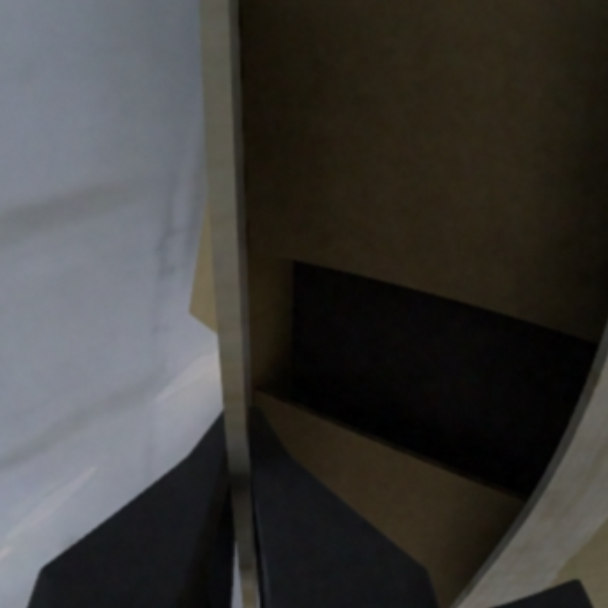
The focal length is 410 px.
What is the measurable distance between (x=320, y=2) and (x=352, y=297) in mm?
122

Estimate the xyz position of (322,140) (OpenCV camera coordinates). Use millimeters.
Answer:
(8, -57, 137)

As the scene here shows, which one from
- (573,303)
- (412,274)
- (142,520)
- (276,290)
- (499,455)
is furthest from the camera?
(276,290)

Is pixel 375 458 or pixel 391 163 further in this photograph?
pixel 375 458

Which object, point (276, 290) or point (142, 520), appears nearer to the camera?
point (142, 520)

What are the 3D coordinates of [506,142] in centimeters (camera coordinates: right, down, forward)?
(6.0, -4.8, 10.5)

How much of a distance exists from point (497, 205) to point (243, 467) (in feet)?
0.33

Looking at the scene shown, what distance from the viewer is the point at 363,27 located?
11.3 centimetres

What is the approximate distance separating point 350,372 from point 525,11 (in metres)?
0.17

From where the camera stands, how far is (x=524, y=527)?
0.08 meters

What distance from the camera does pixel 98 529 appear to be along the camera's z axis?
0.05m

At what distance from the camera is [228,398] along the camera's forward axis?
63 mm

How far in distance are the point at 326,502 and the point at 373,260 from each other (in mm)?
99

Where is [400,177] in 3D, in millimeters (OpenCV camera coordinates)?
(32, -41, 128)

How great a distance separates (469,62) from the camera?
0.333 ft

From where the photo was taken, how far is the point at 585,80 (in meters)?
0.09

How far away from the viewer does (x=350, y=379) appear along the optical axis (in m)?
0.20

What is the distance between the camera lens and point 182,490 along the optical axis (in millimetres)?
60

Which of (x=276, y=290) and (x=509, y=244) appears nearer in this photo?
(x=509, y=244)

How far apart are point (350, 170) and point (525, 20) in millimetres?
78

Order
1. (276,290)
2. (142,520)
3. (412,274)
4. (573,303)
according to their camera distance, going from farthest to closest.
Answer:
(276,290) > (412,274) > (573,303) > (142,520)

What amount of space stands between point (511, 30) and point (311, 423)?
0.576 ft

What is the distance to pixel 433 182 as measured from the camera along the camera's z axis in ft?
0.40
